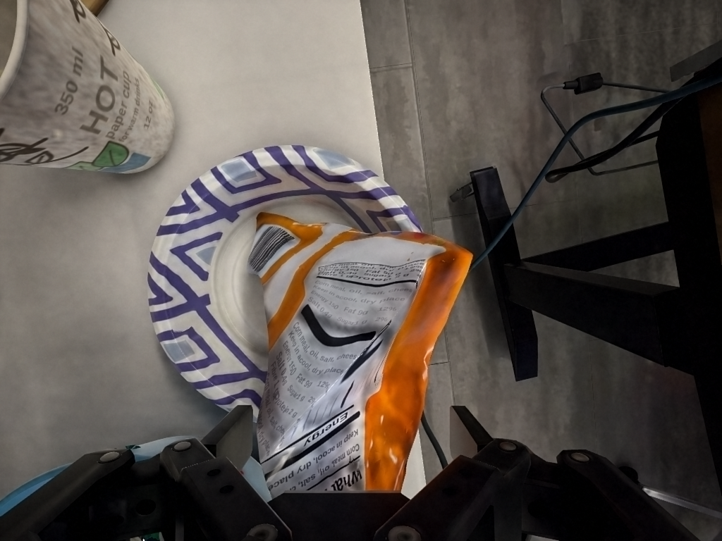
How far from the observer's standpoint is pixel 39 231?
211 millimetres

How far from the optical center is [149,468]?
103 mm

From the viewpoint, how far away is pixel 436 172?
106.9cm

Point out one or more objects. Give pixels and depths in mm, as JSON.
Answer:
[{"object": "snack bag", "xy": [355, 401], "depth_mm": 143}, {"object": "power cord", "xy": [684, 90], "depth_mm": 319}]

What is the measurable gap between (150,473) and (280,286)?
8.1 centimetres

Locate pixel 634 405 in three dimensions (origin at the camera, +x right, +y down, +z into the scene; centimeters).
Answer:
(92.5, 45.7, 117.2)

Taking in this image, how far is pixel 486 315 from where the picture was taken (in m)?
1.12

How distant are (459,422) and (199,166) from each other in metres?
0.20

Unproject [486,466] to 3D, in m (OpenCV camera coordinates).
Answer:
(0.031, 0.049, 0.086)

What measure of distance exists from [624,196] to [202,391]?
4.359 feet

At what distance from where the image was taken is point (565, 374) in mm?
1151

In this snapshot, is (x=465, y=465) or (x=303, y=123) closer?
(x=465, y=465)

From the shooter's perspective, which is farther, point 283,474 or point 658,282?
point 658,282

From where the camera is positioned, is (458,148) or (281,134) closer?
(281,134)

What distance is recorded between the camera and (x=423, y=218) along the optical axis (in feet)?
3.55

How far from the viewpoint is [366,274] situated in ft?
0.45

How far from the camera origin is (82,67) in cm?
12.2

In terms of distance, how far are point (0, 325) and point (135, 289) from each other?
0.09 metres
